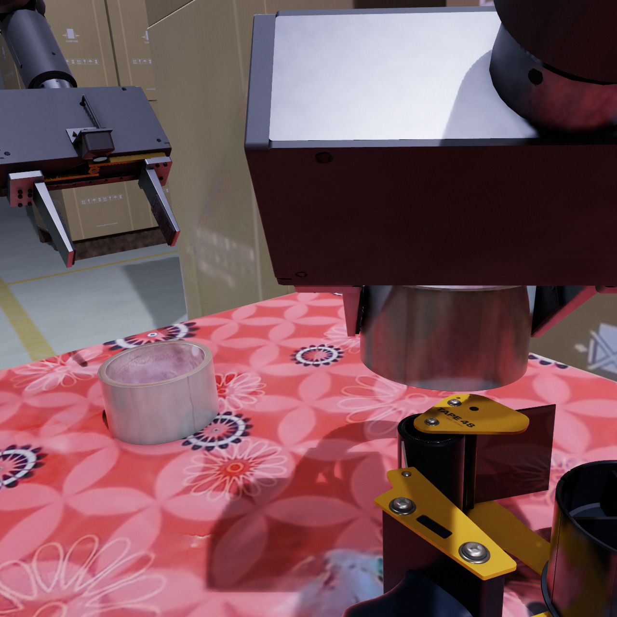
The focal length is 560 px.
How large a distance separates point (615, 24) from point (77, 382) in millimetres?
518

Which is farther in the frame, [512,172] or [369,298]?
[369,298]

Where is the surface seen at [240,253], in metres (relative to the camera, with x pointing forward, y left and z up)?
(1.425, 0.174, 0.140)

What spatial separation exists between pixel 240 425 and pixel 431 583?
238 millimetres

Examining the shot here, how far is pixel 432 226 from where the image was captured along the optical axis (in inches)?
6.49

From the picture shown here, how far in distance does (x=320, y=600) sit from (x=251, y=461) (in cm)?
12.7

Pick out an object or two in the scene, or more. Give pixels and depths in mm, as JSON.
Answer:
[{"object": "beige tape roll", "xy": [165, 389], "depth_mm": 399}]

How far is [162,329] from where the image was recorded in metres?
0.644

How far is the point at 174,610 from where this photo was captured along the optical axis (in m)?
0.268

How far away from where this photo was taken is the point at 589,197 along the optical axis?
0.149 m

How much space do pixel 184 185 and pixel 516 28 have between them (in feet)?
5.398

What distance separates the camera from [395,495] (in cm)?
23.2

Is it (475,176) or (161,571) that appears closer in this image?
(475,176)

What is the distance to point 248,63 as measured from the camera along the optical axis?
1.153 m

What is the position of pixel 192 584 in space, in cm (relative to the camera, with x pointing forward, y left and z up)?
(28.3, 5.9, -14.0)

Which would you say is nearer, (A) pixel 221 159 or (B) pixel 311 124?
(B) pixel 311 124

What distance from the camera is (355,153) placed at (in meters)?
0.133

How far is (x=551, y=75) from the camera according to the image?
11.8cm
